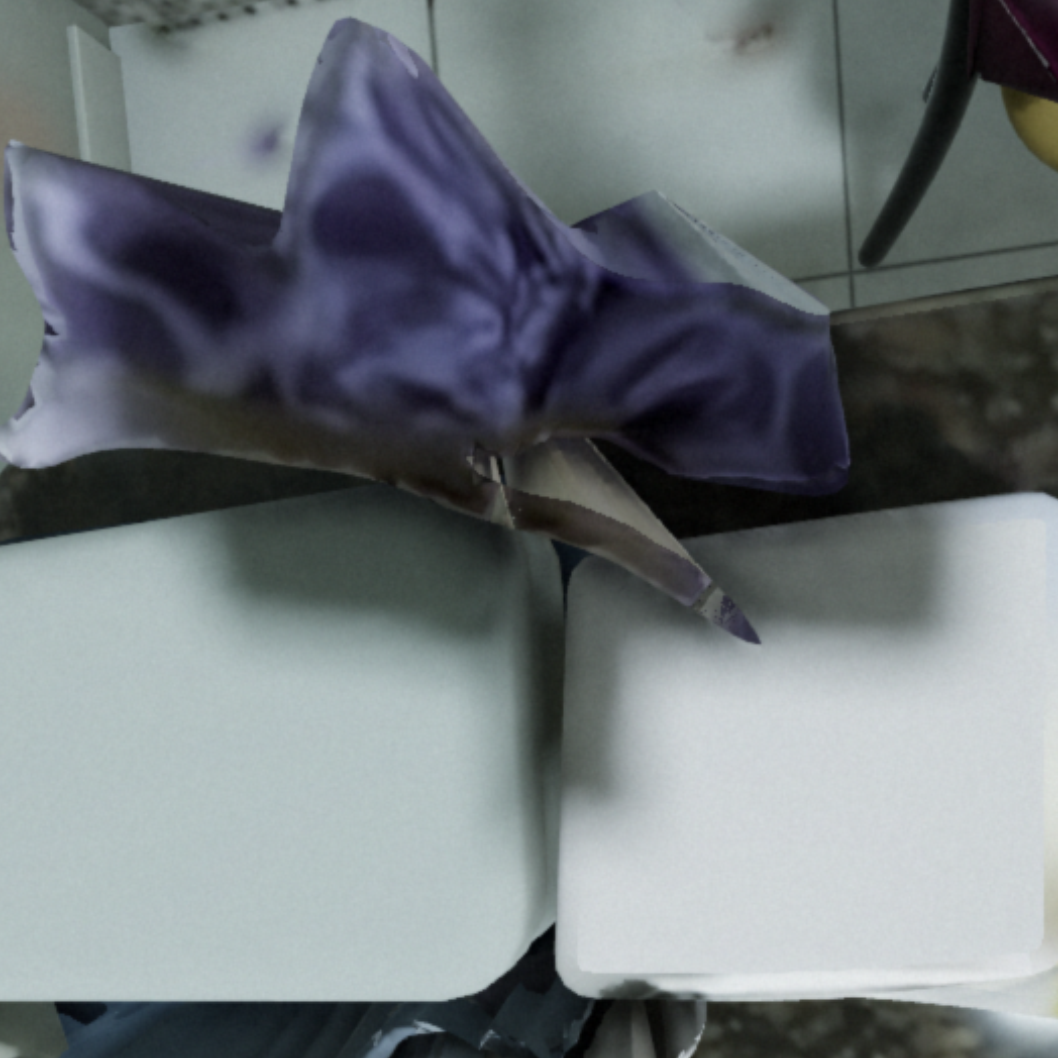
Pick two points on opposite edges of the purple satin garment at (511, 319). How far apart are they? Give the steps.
Actual span ≈ 15.3 cm
Opposite edges: (4, 198), (841, 399)
Apparent span = sqrt((841 - 4)^2 + (399 - 198)^2) = 861 px
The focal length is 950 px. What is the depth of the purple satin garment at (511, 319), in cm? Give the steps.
Distance from the camera = focal length * actual span / apparent span = 950 * 15.3 / 861 = 16.9 cm
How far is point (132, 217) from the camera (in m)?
0.17
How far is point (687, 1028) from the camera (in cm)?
19.7
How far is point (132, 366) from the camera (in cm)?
16.5
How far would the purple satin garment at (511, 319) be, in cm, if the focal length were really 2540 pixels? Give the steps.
Distance from the camera = focal length * actual span / apparent span = 2540 * 15.3 / 861 = 45.1 cm
